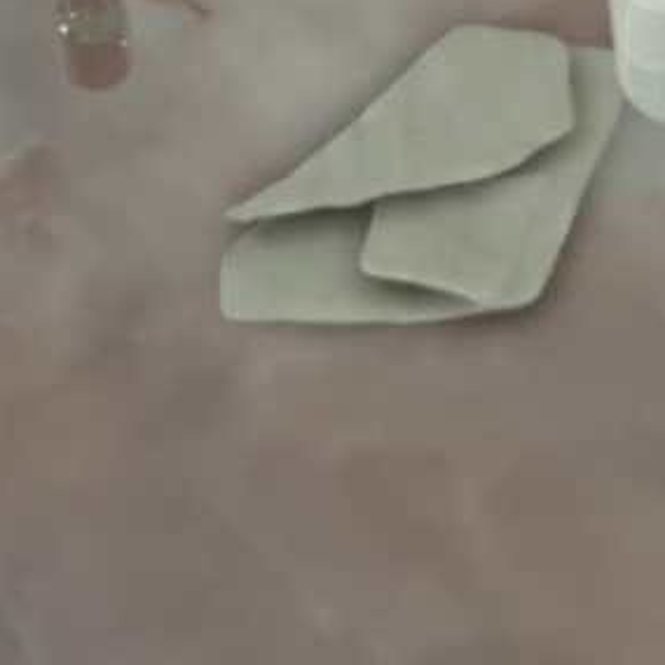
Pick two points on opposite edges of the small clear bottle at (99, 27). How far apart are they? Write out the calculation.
Physical span: about 2.0 cm
Opposite edges: (53, 34), (128, 23)
Span in pixels = sqrt((128 - 53)^2 + (34 - 23)^2) = 76 px
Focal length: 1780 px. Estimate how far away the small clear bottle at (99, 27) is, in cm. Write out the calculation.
Depth = focal length * physical span / span in pixels = 1780 * 2.0 / 76 = 46.8 cm
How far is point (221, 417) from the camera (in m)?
0.438
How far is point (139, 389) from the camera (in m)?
0.442
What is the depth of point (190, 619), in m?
0.408
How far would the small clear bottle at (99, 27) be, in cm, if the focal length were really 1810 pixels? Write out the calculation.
Depth = focal length * physical span / span in pixels = 1810 * 2.0 / 76 = 47.6 cm
